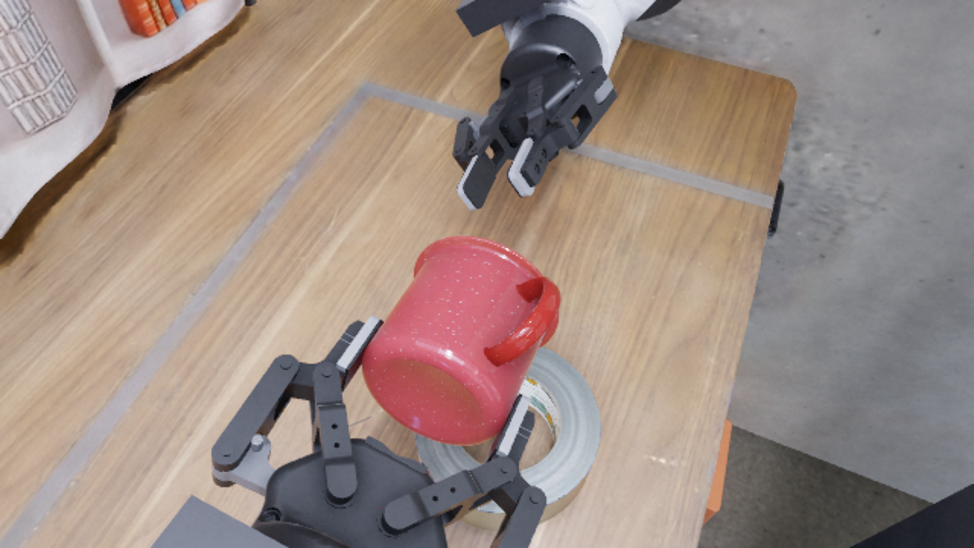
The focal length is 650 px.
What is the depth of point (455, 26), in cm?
86.4
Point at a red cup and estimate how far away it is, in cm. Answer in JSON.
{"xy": [437, 369], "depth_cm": 30.6}
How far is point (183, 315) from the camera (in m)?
0.60
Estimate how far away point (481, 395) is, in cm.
30.7
